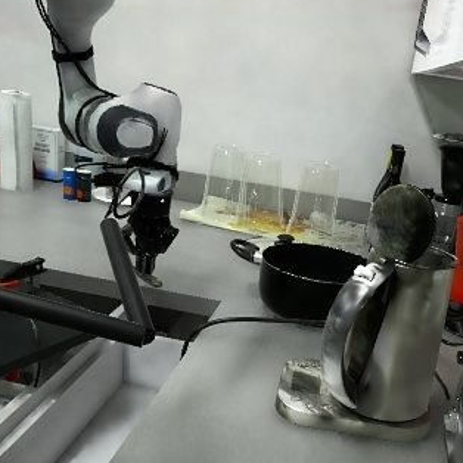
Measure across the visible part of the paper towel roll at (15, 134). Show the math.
Physical span ≈ 28.0 cm
Opposite edges: (13, 91), (18, 190)
Apparent span = √((18 - 13)² + (190 - 91)²) = 99 px
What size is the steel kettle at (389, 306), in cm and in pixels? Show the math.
Physical span ≈ 32.0 cm
Opposite edges: (364, 418), (416, 187)
Apparent span = √((416 - 364)² + (418 - 187)²) = 237 px
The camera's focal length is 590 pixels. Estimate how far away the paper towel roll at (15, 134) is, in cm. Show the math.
Depth = focal length · physical span / apparent span = 590 · 28.0 / 99 = 166.9 cm
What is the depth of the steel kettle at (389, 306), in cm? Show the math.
Depth = focal length · physical span / apparent span = 590 · 32.0 / 237 = 79.7 cm
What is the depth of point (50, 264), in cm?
125.8
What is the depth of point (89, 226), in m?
1.546
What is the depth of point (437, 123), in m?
1.755
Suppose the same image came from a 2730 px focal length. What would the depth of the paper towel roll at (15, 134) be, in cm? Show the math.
Depth = focal length · physical span / apparent span = 2730 · 28.0 / 99 = 772.1 cm
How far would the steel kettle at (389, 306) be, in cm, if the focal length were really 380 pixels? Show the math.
Depth = focal length · physical span / apparent span = 380 · 32.0 / 237 = 51.3 cm
